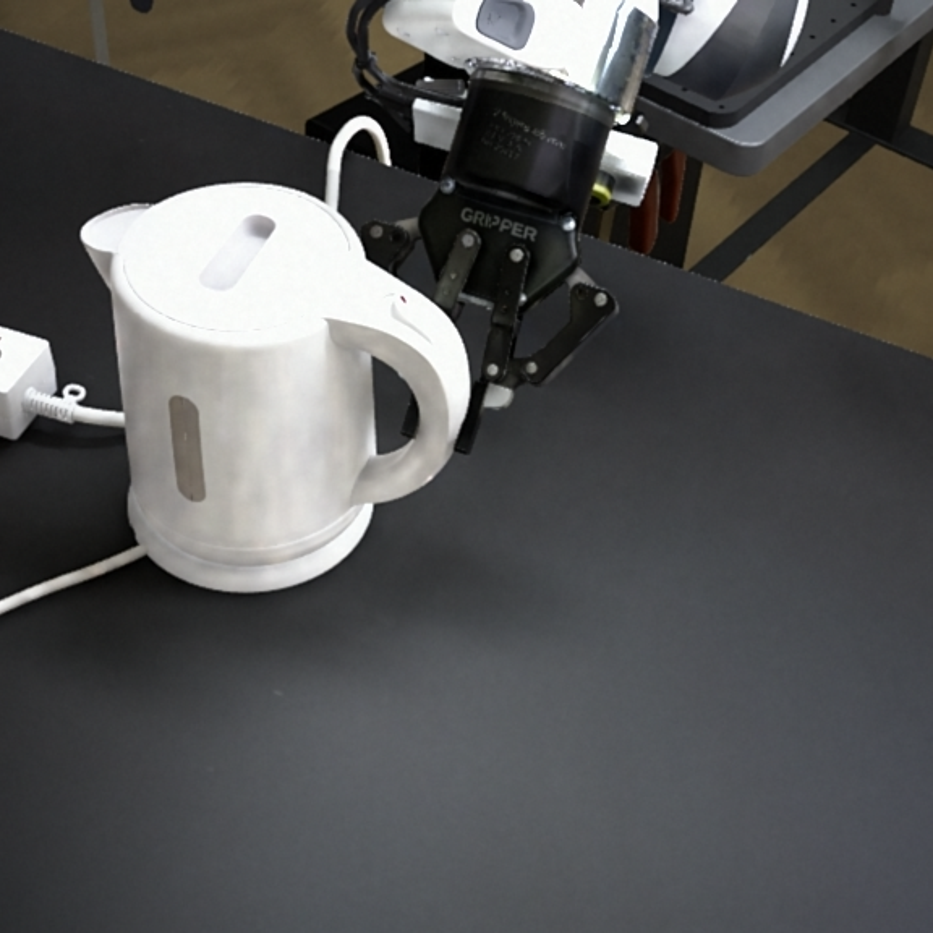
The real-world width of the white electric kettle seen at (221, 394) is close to 16.9 centimeters.
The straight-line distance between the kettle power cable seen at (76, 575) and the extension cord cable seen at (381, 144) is 49.9 centimeters.
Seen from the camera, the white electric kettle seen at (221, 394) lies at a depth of 76.3 centimeters.
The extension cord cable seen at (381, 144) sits 123.2 centimeters from the camera.
